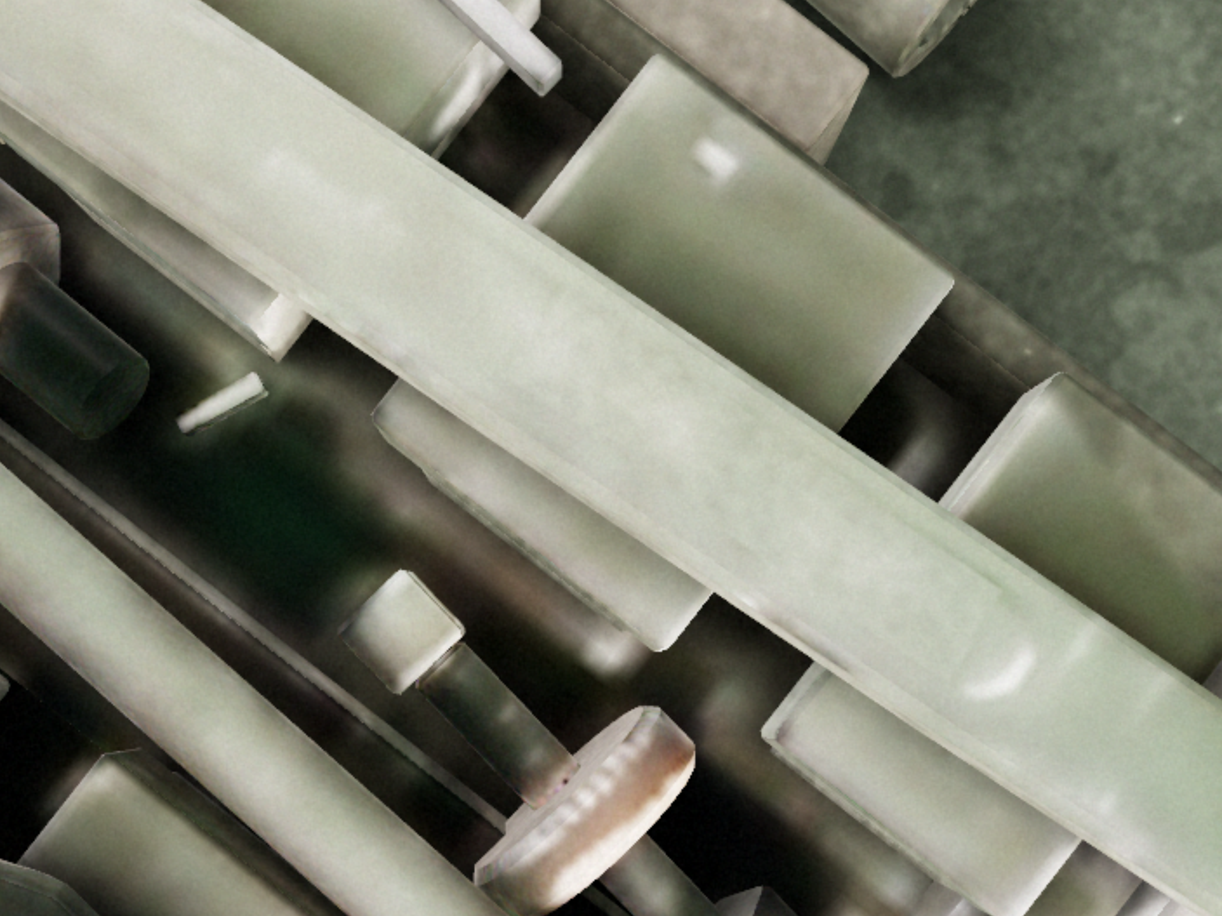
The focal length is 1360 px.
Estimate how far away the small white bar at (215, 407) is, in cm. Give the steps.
Real span ≈ 1.3 cm
Edges: (179, 428), (262, 382)
Span in the image = √((262 - 179)² + (428 - 382)²) = 95 px
Distance from the camera = focal length × real span / span in the image = 1360 × 1.3 / 95 = 18.6 cm
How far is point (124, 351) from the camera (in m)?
0.181
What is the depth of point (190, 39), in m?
0.154
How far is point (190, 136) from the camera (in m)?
0.154
